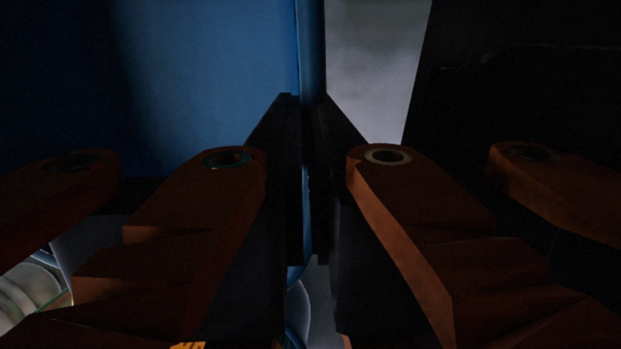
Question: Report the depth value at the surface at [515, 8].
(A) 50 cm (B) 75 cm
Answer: B

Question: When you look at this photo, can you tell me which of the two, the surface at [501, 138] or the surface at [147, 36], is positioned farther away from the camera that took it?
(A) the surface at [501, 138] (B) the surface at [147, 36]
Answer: A

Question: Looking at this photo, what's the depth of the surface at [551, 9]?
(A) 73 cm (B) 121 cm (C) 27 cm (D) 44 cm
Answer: A

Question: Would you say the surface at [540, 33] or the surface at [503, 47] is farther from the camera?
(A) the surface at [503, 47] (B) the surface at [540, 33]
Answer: B

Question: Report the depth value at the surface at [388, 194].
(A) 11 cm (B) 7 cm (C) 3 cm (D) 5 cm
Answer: C

